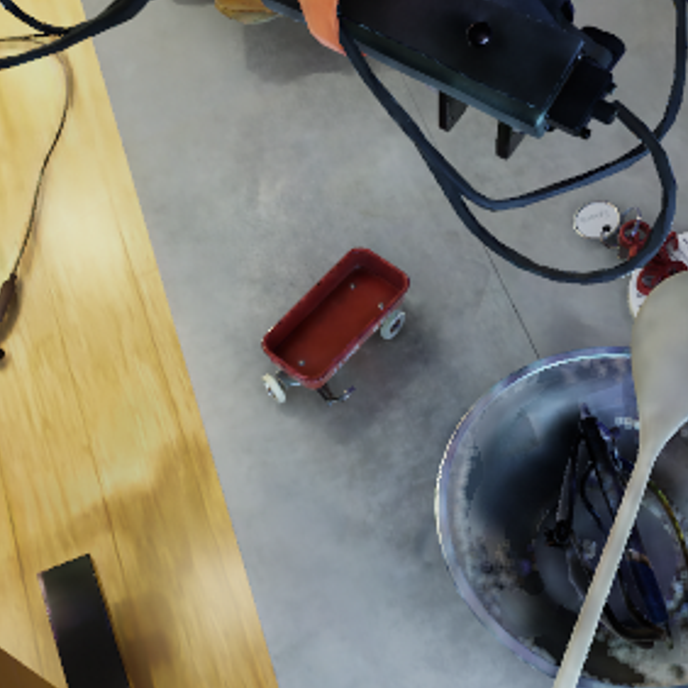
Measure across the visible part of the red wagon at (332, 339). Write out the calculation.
Physical span ≈ 11.7 cm
Edges: (273, 398), (401, 271)
Apparent span = √((401 − 273)² + (398 − 271)²) = 180 px
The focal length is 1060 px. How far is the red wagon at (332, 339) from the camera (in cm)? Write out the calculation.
Distance = focal length × physical span / apparent span = 1060 × 11.7 / 180 = 68.9 cm
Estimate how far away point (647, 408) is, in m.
0.568
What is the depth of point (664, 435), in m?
0.559
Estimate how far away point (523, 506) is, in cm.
63.6
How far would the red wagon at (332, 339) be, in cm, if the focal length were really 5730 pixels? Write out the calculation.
Distance = focal length × physical span / apparent span = 5730 × 11.7 / 180 = 372.4 cm
